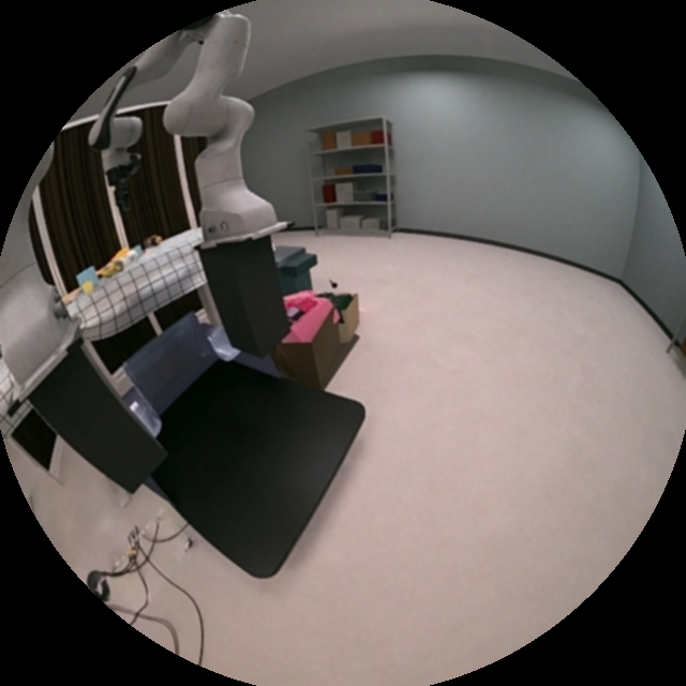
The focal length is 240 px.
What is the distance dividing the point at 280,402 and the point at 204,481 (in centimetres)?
37.7

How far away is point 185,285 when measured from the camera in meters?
0.657

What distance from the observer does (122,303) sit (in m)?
0.474

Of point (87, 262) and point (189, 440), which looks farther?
point (87, 262)

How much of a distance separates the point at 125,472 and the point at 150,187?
1621mm

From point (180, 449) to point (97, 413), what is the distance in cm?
47.5

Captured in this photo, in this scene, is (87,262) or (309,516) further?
(87,262)

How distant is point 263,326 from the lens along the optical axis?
0.630 m

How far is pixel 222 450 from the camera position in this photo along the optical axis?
25.68 inches

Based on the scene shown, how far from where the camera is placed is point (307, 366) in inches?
38.70

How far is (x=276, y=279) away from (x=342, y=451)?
515 millimetres

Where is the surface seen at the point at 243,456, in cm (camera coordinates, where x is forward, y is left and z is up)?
(64.0, 29.9, -34.1)

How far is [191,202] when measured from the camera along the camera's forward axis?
126.3 centimetres

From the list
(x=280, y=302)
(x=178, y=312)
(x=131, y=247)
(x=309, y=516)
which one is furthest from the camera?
(x=178, y=312)

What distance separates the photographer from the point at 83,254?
2.452ft

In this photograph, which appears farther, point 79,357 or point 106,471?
point 106,471

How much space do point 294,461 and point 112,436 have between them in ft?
1.568

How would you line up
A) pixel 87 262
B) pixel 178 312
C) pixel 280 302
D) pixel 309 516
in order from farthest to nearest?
pixel 178 312
pixel 87 262
pixel 280 302
pixel 309 516

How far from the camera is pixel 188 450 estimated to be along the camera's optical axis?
64.4 centimetres

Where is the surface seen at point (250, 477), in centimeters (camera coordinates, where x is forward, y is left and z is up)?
(58.3, 26.2, -38.1)

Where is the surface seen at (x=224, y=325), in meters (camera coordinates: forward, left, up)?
(0.655, 0.347, 0.052)

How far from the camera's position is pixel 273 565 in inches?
15.16

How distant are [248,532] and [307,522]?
158 millimetres
